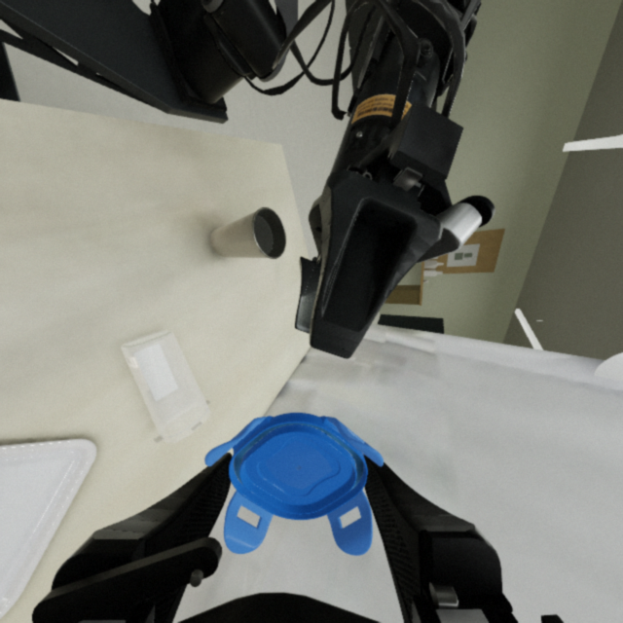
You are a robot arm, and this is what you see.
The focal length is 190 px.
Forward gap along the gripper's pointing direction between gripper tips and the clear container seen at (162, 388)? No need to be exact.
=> Along the gripper's pointing direction, the clear container seen at (162, 388) lies ahead of the fingertips by 16 cm.
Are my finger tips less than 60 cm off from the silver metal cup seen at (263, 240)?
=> yes
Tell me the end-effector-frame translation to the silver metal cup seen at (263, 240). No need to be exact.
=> Measured from the fingertips in the tool frame, the silver metal cup seen at (263, 240) lies 9 cm to the left, 26 cm up and 24 cm forward.
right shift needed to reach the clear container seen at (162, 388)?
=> no
